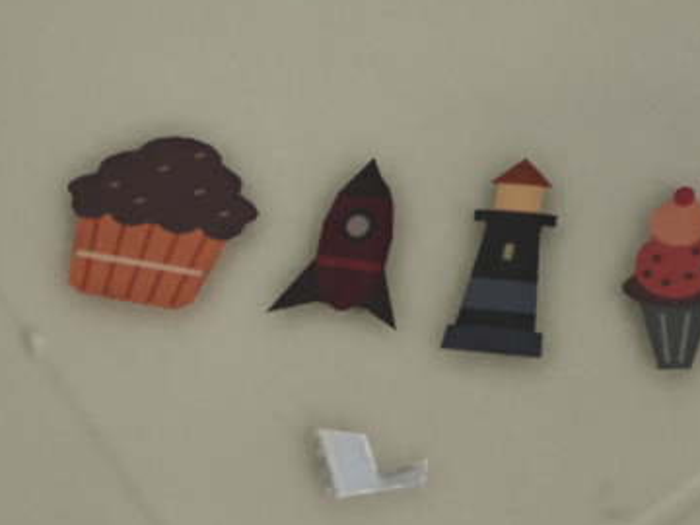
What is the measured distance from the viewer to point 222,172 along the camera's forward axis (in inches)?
25.27

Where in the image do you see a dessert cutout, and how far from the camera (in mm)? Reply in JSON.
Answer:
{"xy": [667, 263], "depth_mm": 615}

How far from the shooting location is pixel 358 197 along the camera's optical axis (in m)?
0.634

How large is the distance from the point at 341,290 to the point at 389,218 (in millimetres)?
23

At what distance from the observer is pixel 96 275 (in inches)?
25.03

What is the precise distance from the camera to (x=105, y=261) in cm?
63.7

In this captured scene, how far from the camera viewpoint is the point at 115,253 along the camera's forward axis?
0.637 metres

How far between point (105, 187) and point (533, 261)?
0.113 m

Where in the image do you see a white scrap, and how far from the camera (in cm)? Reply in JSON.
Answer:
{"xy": [343, 479], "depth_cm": 60.6}

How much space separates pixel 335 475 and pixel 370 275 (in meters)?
0.053

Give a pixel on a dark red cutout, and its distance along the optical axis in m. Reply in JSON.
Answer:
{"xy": [349, 271], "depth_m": 0.626}

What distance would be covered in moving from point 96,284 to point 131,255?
12 millimetres

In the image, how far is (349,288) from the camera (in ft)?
2.049

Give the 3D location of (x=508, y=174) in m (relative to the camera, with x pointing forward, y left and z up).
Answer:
(0.630, -0.040, 0.022)

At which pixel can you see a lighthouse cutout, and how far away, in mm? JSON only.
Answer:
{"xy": [490, 288], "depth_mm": 619}

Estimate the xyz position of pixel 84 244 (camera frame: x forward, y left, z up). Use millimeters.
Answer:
(640, 68, 5)

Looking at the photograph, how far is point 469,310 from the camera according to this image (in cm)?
61.8

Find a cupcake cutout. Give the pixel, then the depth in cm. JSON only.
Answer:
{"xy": [177, 199], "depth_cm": 64.1}

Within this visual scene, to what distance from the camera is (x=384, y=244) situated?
62.8 cm
